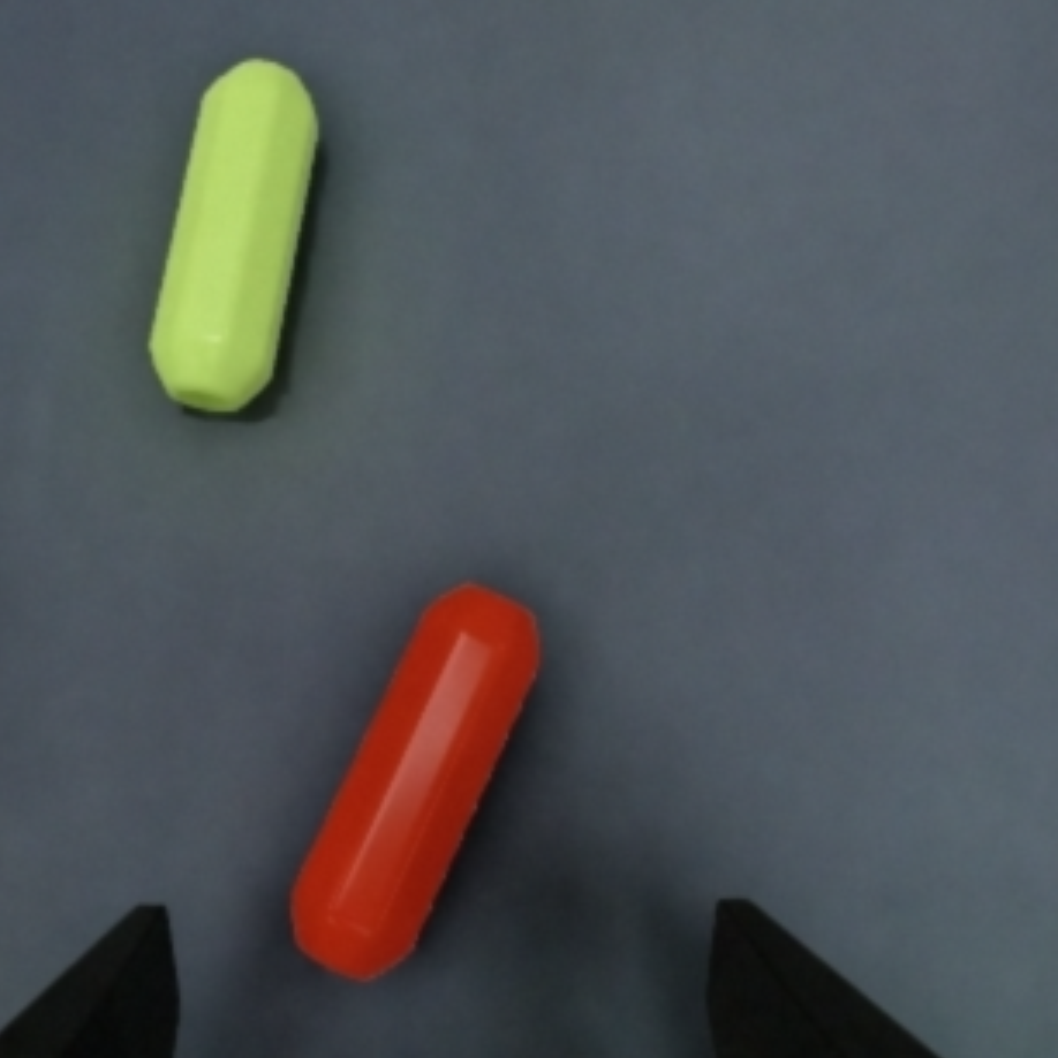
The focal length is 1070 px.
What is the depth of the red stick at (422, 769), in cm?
14.2
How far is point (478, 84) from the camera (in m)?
0.182
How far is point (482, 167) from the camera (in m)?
0.179
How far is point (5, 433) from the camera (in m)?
0.171
